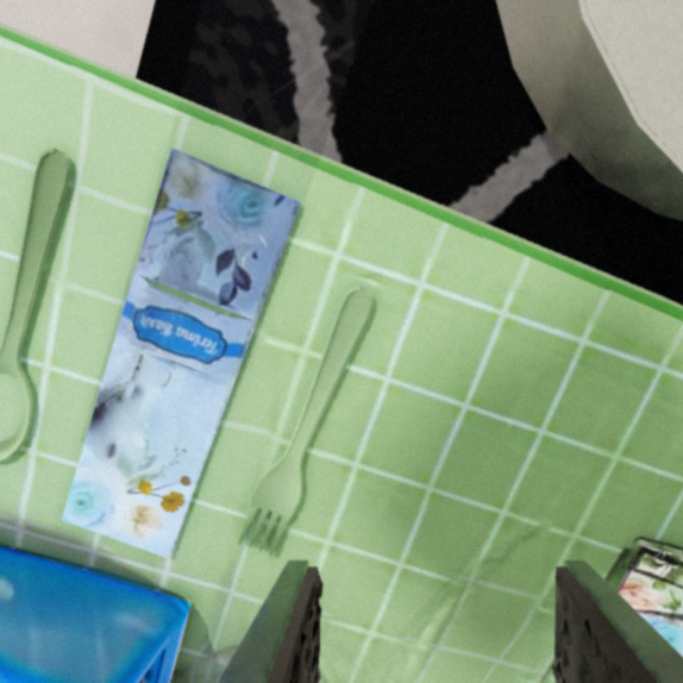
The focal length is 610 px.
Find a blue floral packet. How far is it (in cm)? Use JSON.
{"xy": [237, 217], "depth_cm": 26.9}
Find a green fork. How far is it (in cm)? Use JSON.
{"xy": [338, 351], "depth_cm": 29.4}
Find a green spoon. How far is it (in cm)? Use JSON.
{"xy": [55, 161], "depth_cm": 27.0}
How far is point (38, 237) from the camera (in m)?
0.280
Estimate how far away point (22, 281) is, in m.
0.287
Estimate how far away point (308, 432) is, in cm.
30.6
